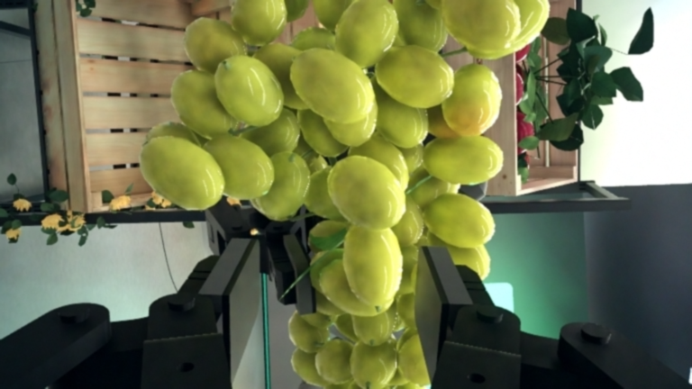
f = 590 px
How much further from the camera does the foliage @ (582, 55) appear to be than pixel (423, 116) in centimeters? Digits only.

87.6

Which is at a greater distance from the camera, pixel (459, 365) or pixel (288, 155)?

pixel (288, 155)

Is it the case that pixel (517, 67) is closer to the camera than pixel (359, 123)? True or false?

False.

